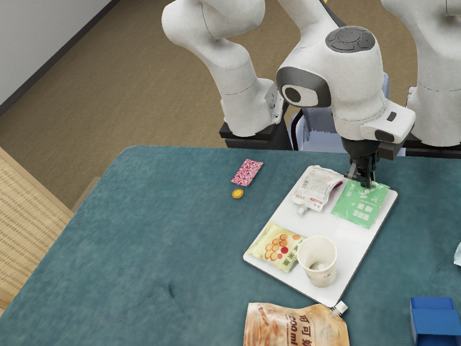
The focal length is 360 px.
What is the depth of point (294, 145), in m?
1.146
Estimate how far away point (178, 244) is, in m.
0.890
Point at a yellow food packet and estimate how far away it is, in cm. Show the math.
Pixel: (276, 243)
Opposite edges: (268, 262), (285, 228)
Size in pixels = sqrt((285 - 268)**2 + (262 - 228)**2) = 38 px
True size ~ 8.5 cm
Depth = focal length * true size / size in pixels = 360 * 8.5 / 38 = 80.5 cm
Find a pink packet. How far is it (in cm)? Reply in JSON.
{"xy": [246, 176], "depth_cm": 96.7}
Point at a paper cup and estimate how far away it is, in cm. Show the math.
Pixel: (320, 247)
Opposite edges: (316, 235), (316, 286)
Size in pixels = 286 - 235 = 51 px
True size ~ 10.2 cm
Depth = focal length * true size / size in pixels = 360 * 10.2 / 51 = 72.0 cm
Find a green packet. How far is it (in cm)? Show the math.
Pixel: (354, 199)
Opposite edges: (342, 191), (379, 209)
Size in pixels = sqrt((379 - 342)**2 + (209 - 191)**2) = 41 px
True size ~ 8.6 cm
Depth = focal length * true size / size in pixels = 360 * 8.6 / 41 = 75.5 cm
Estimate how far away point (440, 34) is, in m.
0.662
